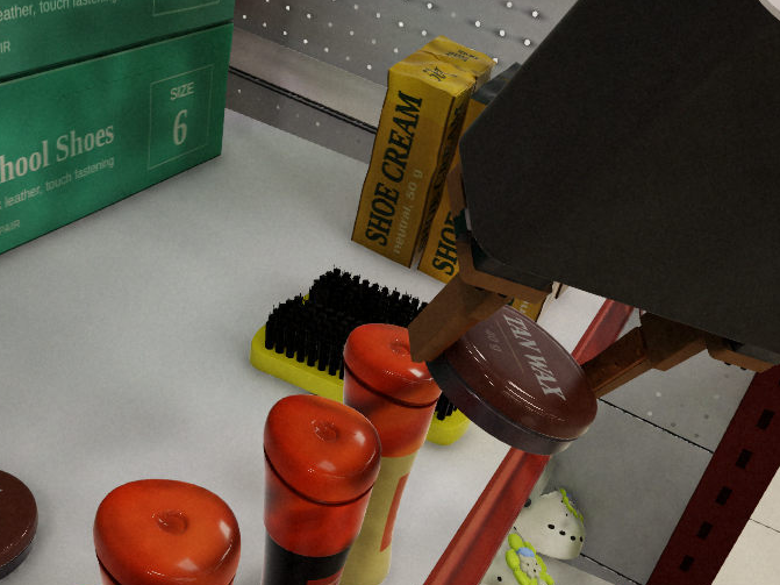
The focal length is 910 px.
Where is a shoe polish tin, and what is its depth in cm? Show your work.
Location: (484, 413)
Endpoints: (428, 370), (561, 452)
Span in pixels = √((561 − 428)² + (452 − 370)²) = 156 px
Physical span ≈ 5.3 cm
Depth = focal length × physical span / span in pixels = 910 × 5.3 / 156 = 30.9 cm
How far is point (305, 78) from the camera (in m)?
0.93
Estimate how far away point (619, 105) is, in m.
0.19
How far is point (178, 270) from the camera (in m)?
0.64
